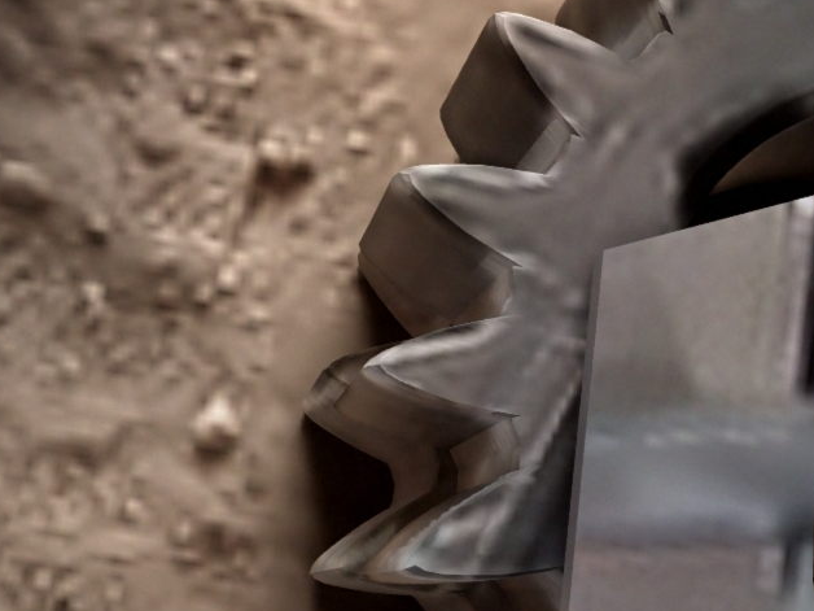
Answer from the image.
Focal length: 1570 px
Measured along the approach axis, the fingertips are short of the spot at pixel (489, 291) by 13 cm.
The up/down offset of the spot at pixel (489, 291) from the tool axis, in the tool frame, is 4 cm down.
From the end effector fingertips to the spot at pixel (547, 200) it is 14 cm.
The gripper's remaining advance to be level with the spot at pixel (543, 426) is 11 cm.
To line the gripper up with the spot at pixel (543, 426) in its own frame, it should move 5 cm to the right and 5 cm down.
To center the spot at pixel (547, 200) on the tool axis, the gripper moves 5 cm to the right and 2 cm down.
